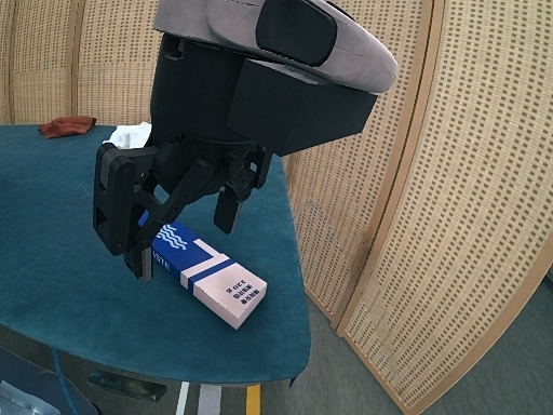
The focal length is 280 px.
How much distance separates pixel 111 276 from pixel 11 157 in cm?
54.8

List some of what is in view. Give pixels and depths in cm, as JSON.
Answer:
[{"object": "toothpaste box", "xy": [187, 255], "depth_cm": 27.9}, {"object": "reddish-brown cloth", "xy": [68, 125], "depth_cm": 59.3}]

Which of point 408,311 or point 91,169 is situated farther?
point 408,311

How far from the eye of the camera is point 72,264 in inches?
9.79

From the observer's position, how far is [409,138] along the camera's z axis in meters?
0.700

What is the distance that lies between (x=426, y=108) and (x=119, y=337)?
800 millimetres

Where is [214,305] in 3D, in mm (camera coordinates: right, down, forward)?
(-57, 90, 238)

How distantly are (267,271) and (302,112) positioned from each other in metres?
0.250

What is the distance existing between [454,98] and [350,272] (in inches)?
27.34

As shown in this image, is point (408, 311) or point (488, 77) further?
point (408, 311)

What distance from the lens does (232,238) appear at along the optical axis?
1.156 ft

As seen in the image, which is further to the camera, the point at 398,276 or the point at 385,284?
the point at 385,284

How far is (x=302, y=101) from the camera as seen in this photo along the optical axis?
7.7cm

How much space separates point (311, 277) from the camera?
1193mm

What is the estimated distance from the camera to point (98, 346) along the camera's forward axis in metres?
0.179

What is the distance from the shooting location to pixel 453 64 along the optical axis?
53.6cm

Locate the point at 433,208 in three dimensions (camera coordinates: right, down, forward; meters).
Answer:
(0.425, 0.001, 0.661)

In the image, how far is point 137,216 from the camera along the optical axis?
16.4cm
